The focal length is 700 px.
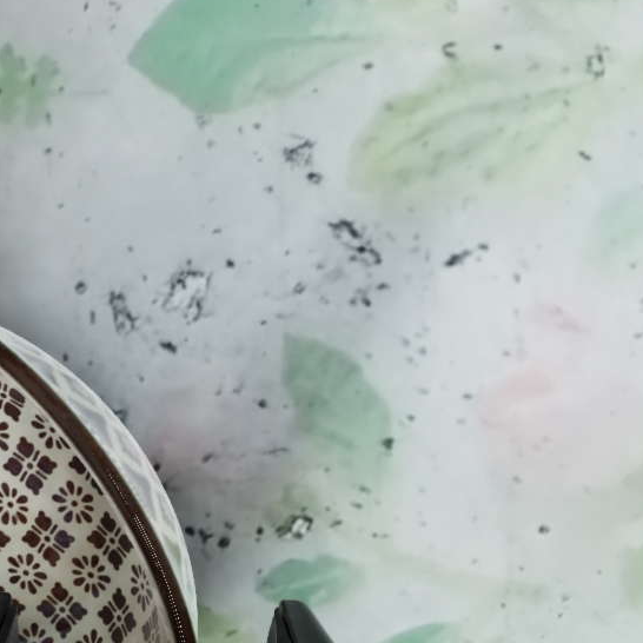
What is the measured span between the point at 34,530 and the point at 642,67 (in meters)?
0.17

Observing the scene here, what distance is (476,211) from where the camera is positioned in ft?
0.46

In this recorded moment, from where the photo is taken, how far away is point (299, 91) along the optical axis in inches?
5.49

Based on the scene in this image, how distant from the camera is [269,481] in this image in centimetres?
14.8

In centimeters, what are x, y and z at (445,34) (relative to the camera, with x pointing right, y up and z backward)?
(2.8, 5.8, -13.6)

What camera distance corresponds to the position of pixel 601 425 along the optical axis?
14.1cm

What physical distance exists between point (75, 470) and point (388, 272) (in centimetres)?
7.6

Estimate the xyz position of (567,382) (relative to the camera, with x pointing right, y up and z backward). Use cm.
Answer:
(5.1, -1.4, -14.0)

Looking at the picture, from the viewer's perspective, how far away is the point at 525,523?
0.472 feet

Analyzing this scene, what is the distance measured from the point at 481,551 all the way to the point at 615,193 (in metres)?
0.08

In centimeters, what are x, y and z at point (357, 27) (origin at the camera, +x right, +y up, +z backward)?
(0.9, 6.0, -13.7)

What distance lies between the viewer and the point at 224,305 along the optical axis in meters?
0.14

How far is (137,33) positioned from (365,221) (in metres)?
0.07

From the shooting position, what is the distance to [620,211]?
136 millimetres

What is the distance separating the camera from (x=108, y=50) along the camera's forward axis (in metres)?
0.14

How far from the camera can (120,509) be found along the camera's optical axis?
3.33 inches

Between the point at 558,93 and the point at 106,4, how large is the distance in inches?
4.03
